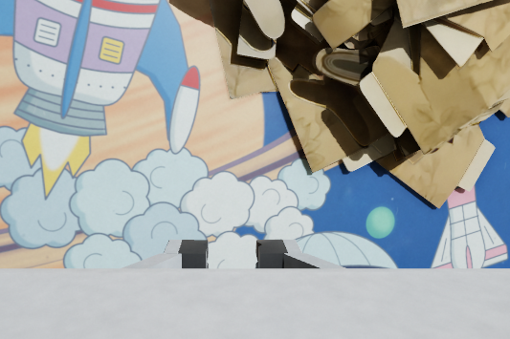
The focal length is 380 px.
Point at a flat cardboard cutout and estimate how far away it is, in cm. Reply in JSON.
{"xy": [263, 9], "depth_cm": 19.6}
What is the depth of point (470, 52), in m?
0.196
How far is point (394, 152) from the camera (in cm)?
24.4
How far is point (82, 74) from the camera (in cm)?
20.0
